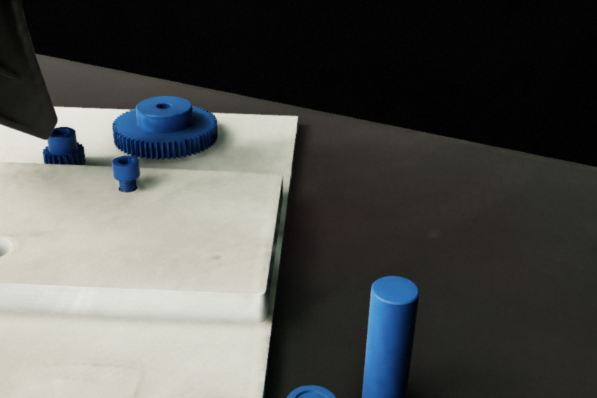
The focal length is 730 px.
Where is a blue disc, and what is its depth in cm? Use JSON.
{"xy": [167, 121], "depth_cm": 42.6}
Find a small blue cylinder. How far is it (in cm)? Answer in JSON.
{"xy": [382, 363], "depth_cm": 24.7}
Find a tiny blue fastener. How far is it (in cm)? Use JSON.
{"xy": [121, 168], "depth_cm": 34.8}
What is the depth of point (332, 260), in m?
0.346
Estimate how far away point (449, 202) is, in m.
0.398
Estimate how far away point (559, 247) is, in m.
0.362
